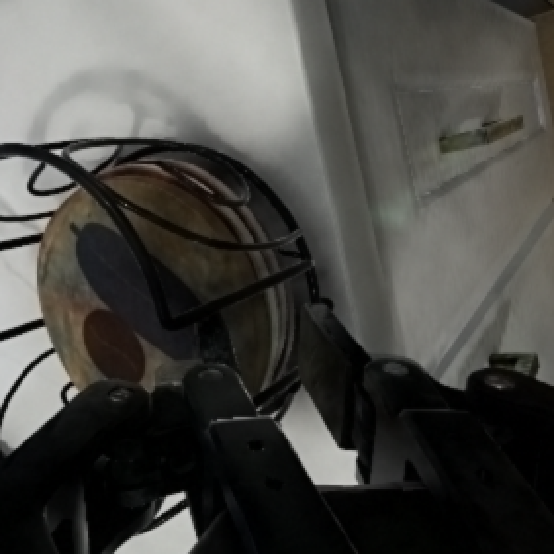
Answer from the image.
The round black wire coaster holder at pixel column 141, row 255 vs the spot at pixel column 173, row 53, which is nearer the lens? the round black wire coaster holder at pixel column 141, row 255
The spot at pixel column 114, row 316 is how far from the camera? 8.2 inches
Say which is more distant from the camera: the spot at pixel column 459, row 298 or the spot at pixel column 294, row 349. the spot at pixel column 459, row 298
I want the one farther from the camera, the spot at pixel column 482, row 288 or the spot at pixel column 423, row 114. the spot at pixel column 482, row 288
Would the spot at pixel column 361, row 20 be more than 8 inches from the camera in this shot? yep
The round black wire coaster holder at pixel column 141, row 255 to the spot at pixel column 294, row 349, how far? 3.9 inches
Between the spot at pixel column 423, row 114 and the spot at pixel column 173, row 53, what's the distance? 8.1 inches
